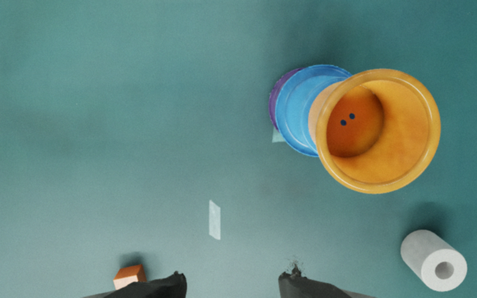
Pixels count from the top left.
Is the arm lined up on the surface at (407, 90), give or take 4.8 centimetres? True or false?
false
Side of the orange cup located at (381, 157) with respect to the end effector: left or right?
right
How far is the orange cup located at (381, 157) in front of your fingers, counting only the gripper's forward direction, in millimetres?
around 78 millimetres
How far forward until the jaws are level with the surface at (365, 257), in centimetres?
around 25.0 centimetres
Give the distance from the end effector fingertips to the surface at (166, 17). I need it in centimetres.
around 29.3 centimetres
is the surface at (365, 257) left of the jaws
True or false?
false
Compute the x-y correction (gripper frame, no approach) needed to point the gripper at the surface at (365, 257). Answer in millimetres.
right by 138 millimetres, down by 109 millimetres
